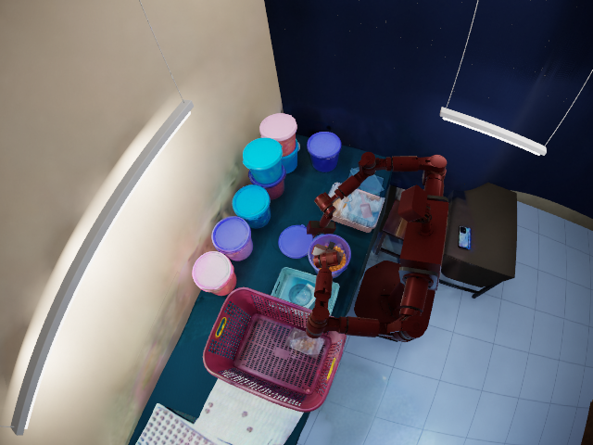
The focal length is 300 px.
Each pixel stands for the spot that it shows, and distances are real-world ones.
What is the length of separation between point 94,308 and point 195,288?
30.60 inches

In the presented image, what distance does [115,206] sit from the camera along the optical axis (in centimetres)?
75.4

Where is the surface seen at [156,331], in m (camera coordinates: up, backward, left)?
(-0.573, -1.387, 0.739)

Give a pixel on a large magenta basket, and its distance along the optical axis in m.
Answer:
(240, 297), 1.366 m

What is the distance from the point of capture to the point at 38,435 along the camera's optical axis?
0.64 m

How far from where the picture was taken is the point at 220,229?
1.59m

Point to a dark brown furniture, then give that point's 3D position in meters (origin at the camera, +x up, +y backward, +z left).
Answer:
(498,227), at (-0.036, -1.788, -1.425)

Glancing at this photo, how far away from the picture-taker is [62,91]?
24.06 inches

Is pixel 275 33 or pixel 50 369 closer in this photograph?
pixel 50 369

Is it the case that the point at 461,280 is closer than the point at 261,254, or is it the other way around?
the point at 261,254

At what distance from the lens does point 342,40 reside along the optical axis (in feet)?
4.47

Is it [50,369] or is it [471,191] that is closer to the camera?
[50,369]

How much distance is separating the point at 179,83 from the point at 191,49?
0.16 meters

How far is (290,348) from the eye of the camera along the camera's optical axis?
1.45 meters

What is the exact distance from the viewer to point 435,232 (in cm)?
108.9

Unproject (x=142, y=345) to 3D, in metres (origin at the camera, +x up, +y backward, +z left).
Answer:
(-0.619, -1.286, 0.778)

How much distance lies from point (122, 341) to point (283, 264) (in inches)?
37.12

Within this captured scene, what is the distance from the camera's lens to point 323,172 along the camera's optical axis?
1.93m

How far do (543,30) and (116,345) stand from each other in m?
2.36
